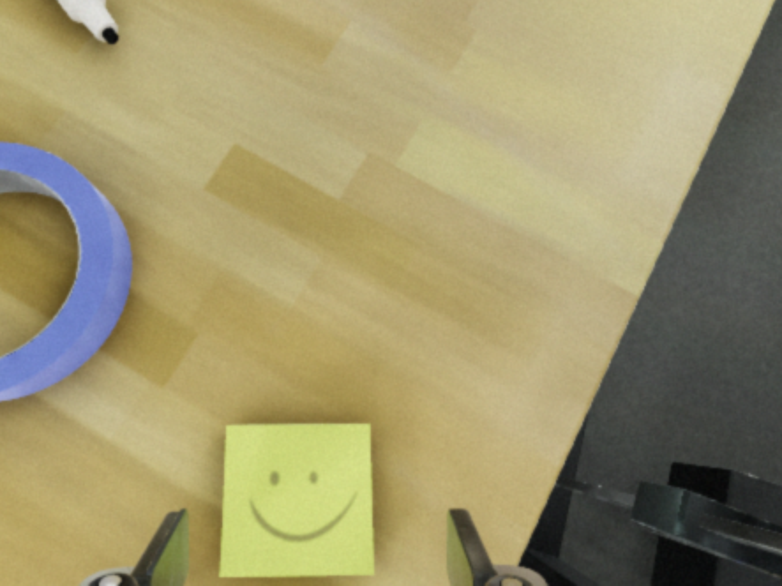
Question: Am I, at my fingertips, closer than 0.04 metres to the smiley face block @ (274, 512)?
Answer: Yes

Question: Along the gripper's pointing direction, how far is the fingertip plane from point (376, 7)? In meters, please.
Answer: 0.094

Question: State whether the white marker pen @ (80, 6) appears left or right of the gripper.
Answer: left

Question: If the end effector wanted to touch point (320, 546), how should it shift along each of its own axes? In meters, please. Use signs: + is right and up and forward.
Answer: [0.000, -0.011, 0.006]

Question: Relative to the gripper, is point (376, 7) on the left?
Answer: No

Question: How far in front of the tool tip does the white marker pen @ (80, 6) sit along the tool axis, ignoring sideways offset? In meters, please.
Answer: 0.074

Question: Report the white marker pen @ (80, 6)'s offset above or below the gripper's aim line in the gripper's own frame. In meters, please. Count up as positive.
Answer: 0.195

